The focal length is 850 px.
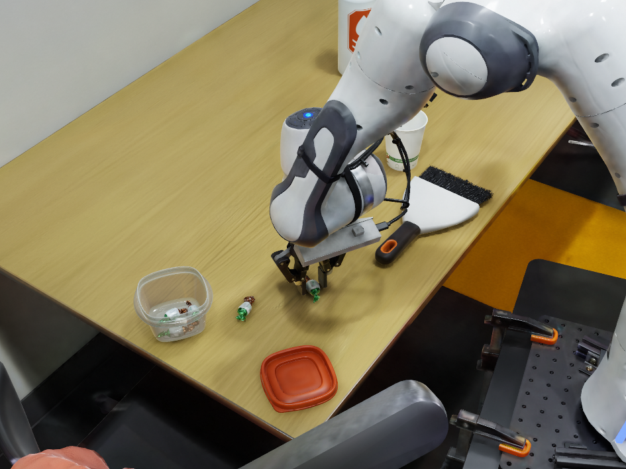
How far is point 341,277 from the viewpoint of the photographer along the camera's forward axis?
1501 millimetres

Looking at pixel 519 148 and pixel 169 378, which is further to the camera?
pixel 519 148

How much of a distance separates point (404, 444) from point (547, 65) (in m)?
0.563

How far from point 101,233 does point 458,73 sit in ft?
3.070

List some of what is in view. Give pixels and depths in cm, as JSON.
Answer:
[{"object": "brush", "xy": [437, 206], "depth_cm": 160.8}, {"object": "clear plastic container", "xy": [151, 303], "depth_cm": 143.3}]

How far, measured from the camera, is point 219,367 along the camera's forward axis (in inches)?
53.29

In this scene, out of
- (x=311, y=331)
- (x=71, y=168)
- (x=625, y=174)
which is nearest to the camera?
(x=625, y=174)

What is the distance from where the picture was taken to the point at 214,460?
154.2cm

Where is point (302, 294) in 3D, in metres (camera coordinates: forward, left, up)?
(1.456, 0.018, -0.102)

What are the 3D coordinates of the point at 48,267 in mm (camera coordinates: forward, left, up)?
(1528, 474, -59)

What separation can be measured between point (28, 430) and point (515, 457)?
0.762 m

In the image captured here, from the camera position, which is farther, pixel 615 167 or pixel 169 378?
pixel 169 378

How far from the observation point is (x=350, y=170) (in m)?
1.189

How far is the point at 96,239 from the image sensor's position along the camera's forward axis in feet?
5.189

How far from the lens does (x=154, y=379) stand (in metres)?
1.636

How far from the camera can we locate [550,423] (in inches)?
46.63

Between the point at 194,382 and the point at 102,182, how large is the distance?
1.818 feet

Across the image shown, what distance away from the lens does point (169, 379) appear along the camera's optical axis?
1640 mm
